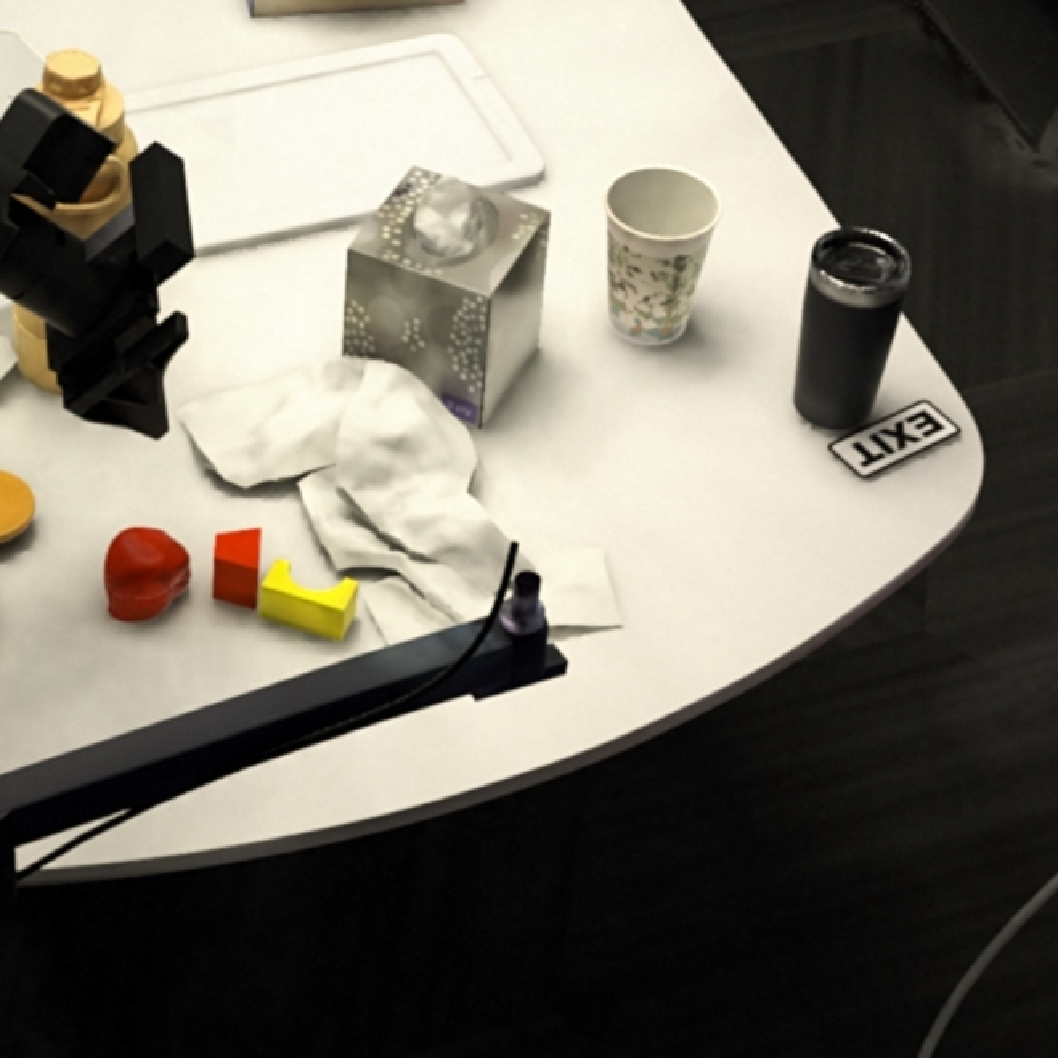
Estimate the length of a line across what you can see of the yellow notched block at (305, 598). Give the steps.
Actual span ≈ 6.8 cm
Opposite edges: (261, 586), (354, 613)
Span in pixels = √((354 − 261)² + (613 − 586)²) = 97 px
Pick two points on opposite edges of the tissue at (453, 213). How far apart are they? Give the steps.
Actual span ≈ 5.5 cm
Opposite edges: (420, 247), (475, 192)
Span in pixels = √((475 − 420)² + (247 − 192)²) = 78 px
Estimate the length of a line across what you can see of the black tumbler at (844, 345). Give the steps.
Actual span ≈ 6.6 cm
Opposite edges: (799, 337), (889, 353)
Span in pixels = √((889 − 799)² + (353 − 337)²) = 91 px
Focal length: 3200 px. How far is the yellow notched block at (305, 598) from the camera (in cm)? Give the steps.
Distance from the camera = focal length × actual span ÷ span in pixels = 3200 × 6.8 ÷ 97 = 224.3 cm
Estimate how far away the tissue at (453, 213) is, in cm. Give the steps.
Distance from the camera = focal length × actual span ÷ span in pixels = 3200 × 5.5 ÷ 78 = 225.6 cm
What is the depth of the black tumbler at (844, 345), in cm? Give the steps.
Distance from the camera = focal length × actual span ÷ span in pixels = 3200 × 6.6 ÷ 91 = 232.1 cm
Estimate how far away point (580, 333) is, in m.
2.431
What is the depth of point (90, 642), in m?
2.161
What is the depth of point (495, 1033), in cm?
280.2
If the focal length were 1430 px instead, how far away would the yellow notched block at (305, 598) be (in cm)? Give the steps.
Distance from the camera = focal length × actual span ÷ span in pixels = 1430 × 6.8 ÷ 97 = 100.2 cm
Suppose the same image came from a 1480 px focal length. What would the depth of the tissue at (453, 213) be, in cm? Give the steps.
Distance from the camera = focal length × actual span ÷ span in pixels = 1480 × 5.5 ÷ 78 = 104.4 cm
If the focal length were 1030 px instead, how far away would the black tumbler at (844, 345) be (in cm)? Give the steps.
Distance from the camera = focal length × actual span ÷ span in pixels = 1030 × 6.6 ÷ 91 = 74.7 cm
